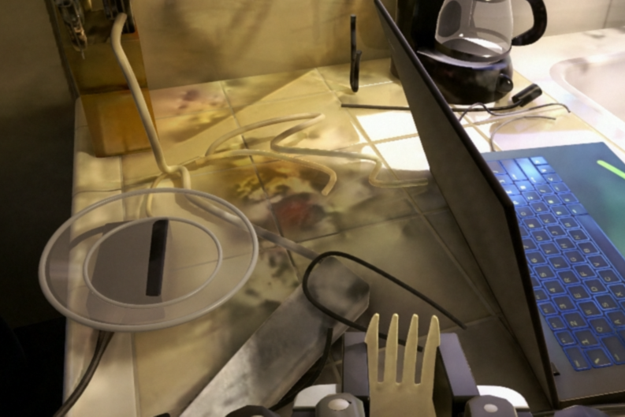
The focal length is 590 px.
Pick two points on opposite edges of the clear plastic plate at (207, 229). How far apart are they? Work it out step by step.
Real size ≈ 18.6 cm
Opposite edges: (38, 278), (257, 241)
Apparent size = √((257 - 38)² + (278 - 241)²) = 222 px
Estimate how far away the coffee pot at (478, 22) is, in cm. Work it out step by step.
Real size ≈ 15.4 cm
Opposite edges: (437, 23), (546, 23)
Apparent size = 546 - 437 = 109 px
Depth = focal length · real size / apparent size = 590 · 15.4 / 109 = 83.4 cm
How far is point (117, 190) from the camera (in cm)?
67.7
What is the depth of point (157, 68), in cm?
86.8
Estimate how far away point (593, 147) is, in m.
0.723
